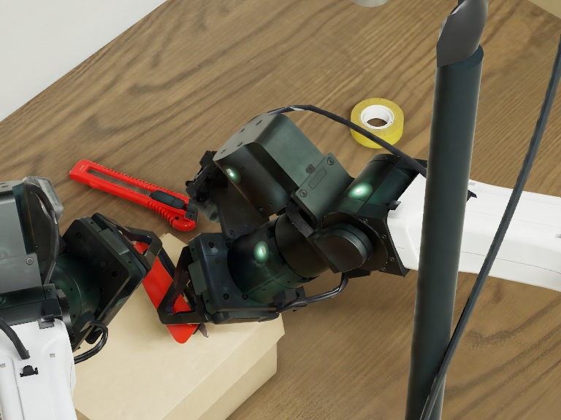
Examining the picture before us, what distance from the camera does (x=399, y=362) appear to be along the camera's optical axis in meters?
1.69

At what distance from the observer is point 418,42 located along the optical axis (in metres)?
1.96

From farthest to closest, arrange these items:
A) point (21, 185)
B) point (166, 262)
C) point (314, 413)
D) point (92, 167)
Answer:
point (92, 167)
point (314, 413)
point (166, 262)
point (21, 185)

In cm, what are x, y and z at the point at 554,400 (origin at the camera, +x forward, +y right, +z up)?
(166.3, 25.4, -17.7)

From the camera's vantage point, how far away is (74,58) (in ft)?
6.34

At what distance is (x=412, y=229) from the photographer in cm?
127.4

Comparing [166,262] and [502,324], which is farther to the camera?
[502,324]

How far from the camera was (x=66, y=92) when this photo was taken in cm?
191.8

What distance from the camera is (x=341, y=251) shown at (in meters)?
1.31

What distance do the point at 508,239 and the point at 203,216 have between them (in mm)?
624

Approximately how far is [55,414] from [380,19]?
0.93 metres

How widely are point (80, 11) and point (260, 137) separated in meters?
0.61

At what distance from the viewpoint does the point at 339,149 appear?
186.5 cm

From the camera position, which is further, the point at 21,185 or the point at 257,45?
the point at 257,45

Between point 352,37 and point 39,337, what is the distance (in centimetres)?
81.3

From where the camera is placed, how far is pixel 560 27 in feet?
6.49

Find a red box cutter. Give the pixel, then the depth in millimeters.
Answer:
[106,183], 1822 millimeters

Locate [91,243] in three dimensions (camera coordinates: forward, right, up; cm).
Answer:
(142.8, -15.0, -2.7)
